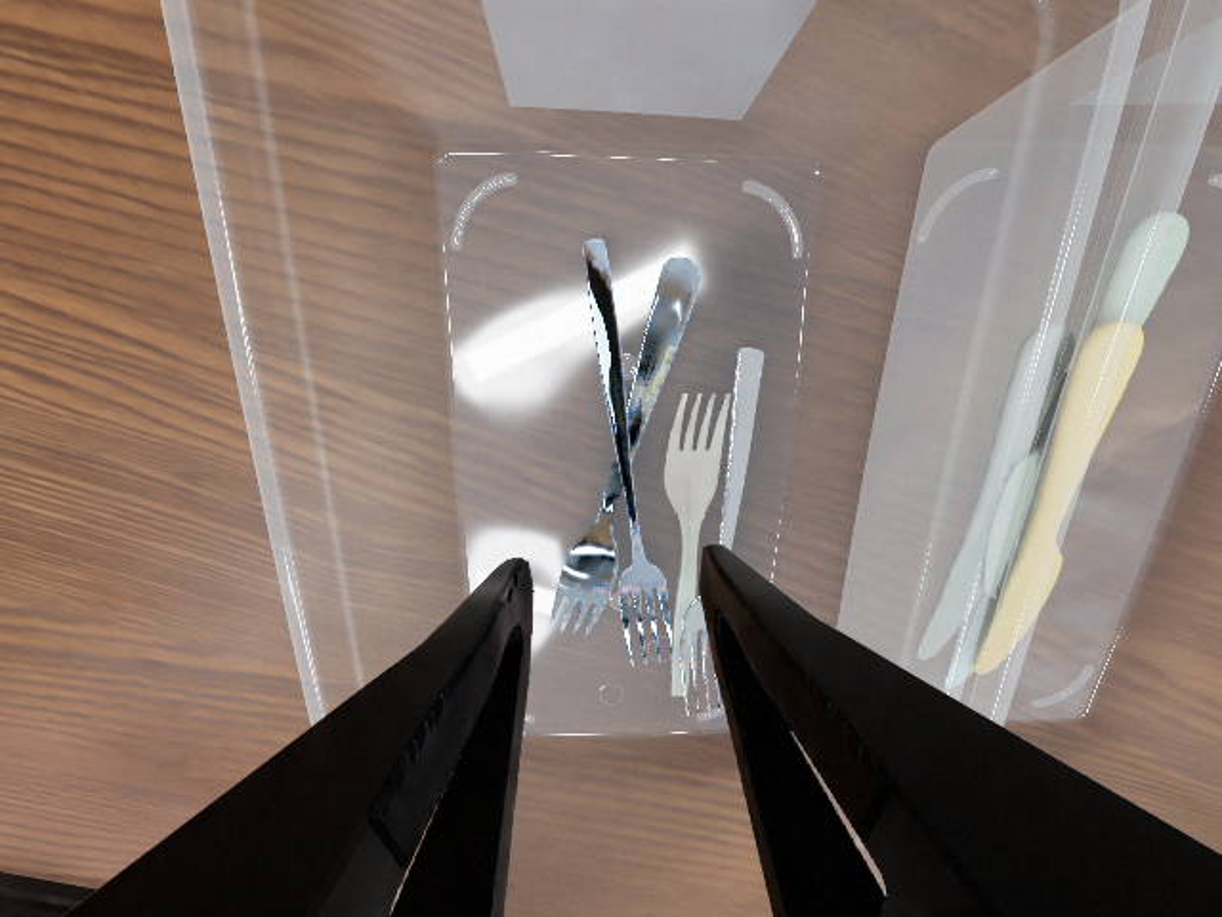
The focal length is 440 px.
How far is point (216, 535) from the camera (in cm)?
21.4
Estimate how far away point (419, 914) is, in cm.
6.2
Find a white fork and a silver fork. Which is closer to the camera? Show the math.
White fork: at (686, 476), depth ≈ 20.7 cm
Silver fork: at (613, 354), depth ≈ 18.4 cm
Depths: 18.4 < 20.7
Answer: silver fork
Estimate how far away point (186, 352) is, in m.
0.191
